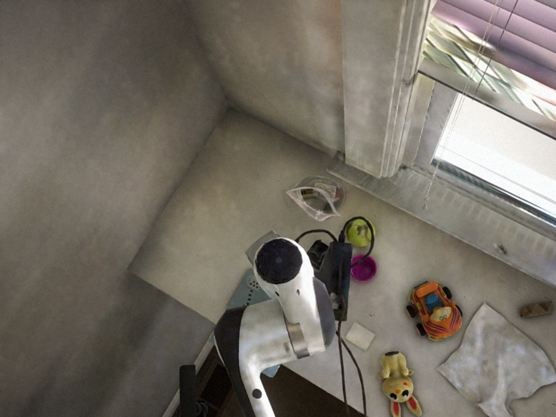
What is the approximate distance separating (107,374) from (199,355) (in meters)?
0.747

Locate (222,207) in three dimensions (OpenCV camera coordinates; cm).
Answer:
(-12.7, -0.3, 144.7)

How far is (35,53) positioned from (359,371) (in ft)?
2.340

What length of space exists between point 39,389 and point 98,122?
0.632m

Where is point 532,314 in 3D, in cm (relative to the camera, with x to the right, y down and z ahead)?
(52.4, 21.8, 128.8)

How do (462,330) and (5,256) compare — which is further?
(462,330)

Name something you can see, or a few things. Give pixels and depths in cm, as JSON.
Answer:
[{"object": "white crumpled sheet", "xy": [482, 378], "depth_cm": 128.1}, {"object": "off-white rectangular slab", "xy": [362, 335], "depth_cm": 133.4}, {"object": "yellow plush toy", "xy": [395, 391], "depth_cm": 125.2}, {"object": "wooden block", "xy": [543, 310], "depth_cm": 128.8}, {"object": "orange toy car", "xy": [442, 310], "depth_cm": 126.4}, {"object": "clear plastic bag", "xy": [328, 192], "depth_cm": 137.7}]

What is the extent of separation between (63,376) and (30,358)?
191mm

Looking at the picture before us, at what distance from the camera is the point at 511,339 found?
128.9 cm

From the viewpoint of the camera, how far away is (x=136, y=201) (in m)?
1.319

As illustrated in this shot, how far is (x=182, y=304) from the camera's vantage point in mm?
1916

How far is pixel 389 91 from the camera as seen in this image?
0.943 metres

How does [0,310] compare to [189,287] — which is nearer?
[0,310]

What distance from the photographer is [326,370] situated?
4.349ft

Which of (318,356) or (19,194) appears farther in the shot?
(318,356)

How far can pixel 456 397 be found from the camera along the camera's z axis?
1283mm

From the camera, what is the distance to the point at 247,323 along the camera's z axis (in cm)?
91.1

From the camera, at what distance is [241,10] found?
3.335ft
